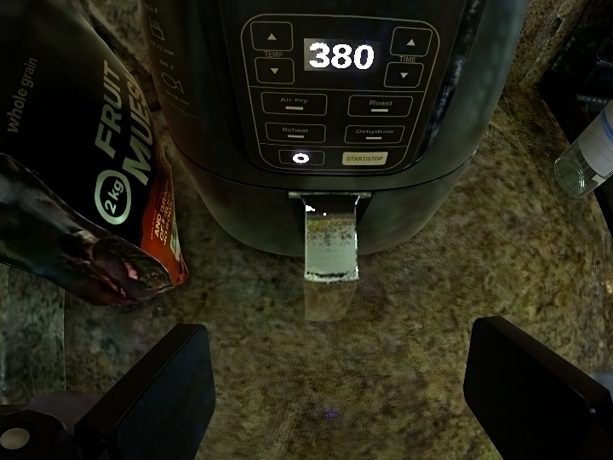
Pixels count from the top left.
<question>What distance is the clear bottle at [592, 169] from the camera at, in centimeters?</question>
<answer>Roughly 31.0 cm</answer>
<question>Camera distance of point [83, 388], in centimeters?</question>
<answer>Roughly 28.8 cm</answer>
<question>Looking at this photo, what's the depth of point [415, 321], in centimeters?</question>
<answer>Roughly 31.9 cm</answer>
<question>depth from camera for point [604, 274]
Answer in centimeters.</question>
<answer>Roughly 32.6 cm</answer>
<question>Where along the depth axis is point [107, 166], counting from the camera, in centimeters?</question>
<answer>Roughly 20.8 cm</answer>
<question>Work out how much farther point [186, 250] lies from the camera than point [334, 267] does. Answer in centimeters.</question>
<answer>Roughly 17.6 cm</answer>
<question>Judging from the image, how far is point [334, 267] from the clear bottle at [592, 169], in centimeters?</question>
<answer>Roughly 40.8 cm</answer>
